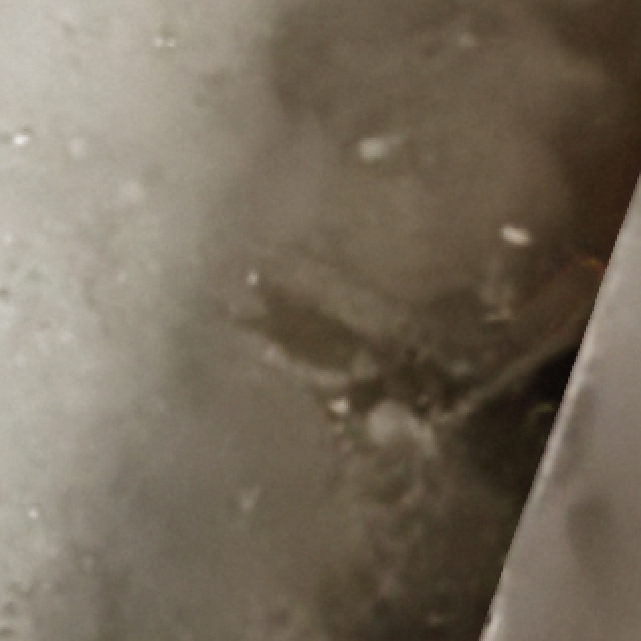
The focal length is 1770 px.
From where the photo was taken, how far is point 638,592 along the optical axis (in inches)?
21.53

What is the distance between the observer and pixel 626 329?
0.57 m

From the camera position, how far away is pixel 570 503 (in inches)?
21.84

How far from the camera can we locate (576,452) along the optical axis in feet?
1.83
